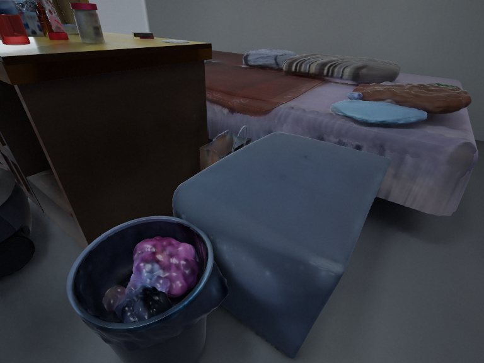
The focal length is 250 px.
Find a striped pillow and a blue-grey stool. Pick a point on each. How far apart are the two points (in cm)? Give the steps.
Striped pillow: at (324, 67), depth ≈ 144.1 cm
Blue-grey stool: at (307, 214), depth ≈ 52.6 cm
Difference across the image ≈ 81.2 cm
Depth difference = 144.1 − 52.6 = 91.5 cm
Distance = √(difference across the image² + depth difference²) = √(81.2² + 91.5²) = 122.3 cm
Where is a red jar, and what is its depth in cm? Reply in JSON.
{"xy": [11, 28], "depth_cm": 61.4}
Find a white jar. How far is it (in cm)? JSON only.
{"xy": [91, 35], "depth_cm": 70.7}
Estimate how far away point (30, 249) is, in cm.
80.7
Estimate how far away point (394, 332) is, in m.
0.697
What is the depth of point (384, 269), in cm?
87.5
